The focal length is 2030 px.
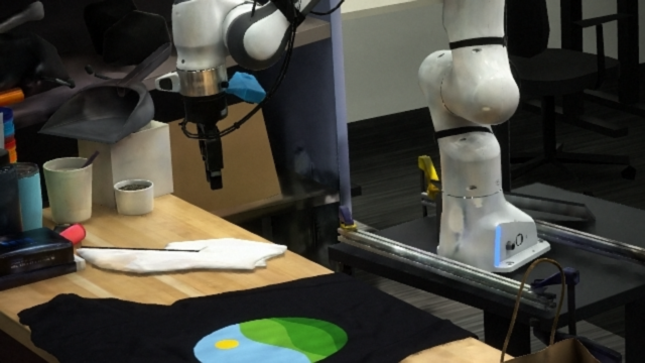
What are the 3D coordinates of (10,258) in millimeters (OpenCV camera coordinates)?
(-588, 145, 3826)

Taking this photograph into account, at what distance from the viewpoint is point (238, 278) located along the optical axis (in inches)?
150.07

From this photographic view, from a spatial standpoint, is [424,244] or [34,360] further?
[424,244]

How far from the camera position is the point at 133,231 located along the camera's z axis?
4.126 meters

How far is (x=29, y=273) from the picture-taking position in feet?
12.584

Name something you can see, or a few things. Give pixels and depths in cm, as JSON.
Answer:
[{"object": "black box", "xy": [46, 242], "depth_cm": 389.0}, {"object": "white cloth", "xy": [242, 259], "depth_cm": 389.3}, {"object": "beige cup", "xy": [68, 202], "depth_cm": 416.4}, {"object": "brown paper bag", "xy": [550, 355], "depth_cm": 260.1}, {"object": "dark flat box", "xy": [57, 271], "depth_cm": 387.0}]

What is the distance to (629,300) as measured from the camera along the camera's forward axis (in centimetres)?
363.2

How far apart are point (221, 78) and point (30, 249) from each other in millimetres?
573

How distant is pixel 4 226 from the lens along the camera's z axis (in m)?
3.953

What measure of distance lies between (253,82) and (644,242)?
83.5 centimetres

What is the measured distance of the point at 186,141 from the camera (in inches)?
192.38

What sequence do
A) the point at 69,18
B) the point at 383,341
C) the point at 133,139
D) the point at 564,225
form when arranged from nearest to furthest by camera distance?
1. the point at 383,341
2. the point at 564,225
3. the point at 133,139
4. the point at 69,18

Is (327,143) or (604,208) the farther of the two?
(327,143)

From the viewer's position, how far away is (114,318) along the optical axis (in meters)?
3.629

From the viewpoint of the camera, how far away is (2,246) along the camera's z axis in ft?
12.727

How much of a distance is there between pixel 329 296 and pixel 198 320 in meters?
0.249

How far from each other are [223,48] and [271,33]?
0.443 ft

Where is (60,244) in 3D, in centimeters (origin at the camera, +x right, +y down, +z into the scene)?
(-49.9, 12.0, 387.6)
